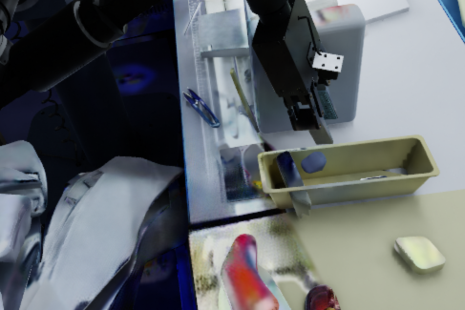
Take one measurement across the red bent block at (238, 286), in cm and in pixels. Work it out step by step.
Physical span ≈ 5.5 cm
Endpoints: (224, 292), (262, 279)
Span in pixels = √((262 − 224)² + (292 − 279)²) = 40 px
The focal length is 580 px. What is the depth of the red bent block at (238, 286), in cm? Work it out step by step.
Distance = focal length × physical span ÷ span in pixels = 580 × 5.5 ÷ 40 = 79.8 cm
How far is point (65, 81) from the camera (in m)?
1.426
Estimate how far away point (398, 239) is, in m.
0.823
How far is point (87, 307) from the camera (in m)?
1.023
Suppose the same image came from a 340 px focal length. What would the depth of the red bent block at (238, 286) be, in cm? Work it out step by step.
Distance = focal length × physical span ÷ span in pixels = 340 × 5.5 ÷ 40 = 46.8 cm
